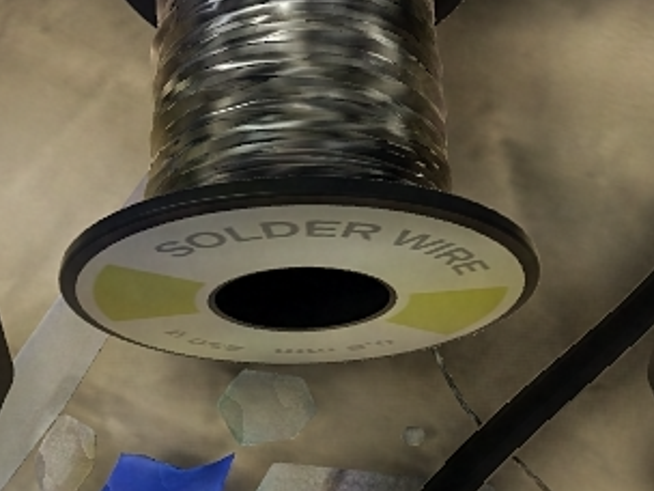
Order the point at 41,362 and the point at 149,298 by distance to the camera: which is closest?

The point at 149,298

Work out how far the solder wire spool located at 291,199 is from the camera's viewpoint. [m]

Approximately 0.077m

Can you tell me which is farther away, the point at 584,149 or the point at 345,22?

The point at 584,149

